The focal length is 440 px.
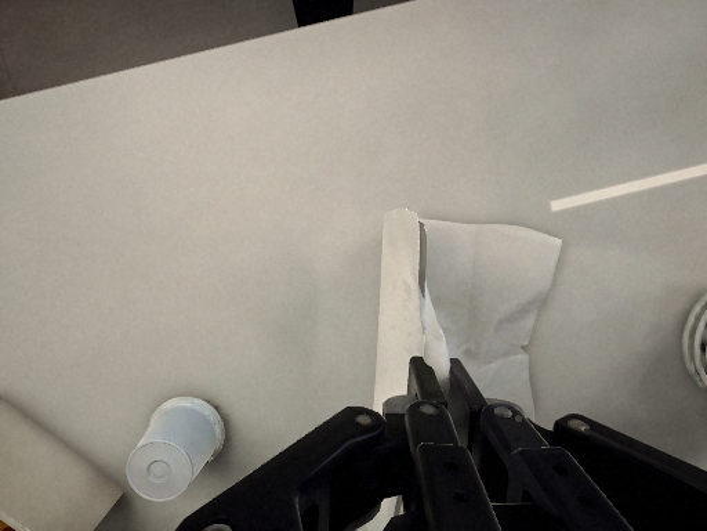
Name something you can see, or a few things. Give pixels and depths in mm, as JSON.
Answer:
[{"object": "white coffee capsule", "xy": [191, 439], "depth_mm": 257}]

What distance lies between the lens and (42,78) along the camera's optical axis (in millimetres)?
1080

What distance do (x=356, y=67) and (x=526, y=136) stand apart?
117 mm

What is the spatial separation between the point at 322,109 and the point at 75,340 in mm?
220

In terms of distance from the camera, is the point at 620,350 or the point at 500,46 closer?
the point at 500,46

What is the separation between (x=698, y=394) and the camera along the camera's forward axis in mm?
302

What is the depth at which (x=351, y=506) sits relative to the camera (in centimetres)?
11.4

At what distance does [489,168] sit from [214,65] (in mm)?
184

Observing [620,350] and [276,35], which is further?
[620,350]

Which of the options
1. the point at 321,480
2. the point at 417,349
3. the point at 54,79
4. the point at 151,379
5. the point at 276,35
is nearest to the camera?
the point at 321,480

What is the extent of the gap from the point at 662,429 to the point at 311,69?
33.9 cm

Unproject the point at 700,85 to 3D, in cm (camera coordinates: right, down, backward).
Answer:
(22.2, -11.5, -27.9)

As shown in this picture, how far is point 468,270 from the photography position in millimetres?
283

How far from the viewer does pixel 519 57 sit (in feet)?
0.901

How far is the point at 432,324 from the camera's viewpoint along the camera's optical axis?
164 mm

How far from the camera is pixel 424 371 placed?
150 millimetres

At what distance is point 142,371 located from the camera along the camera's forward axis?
290 millimetres

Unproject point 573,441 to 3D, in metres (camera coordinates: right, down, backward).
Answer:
(0.056, 0.045, -0.112)
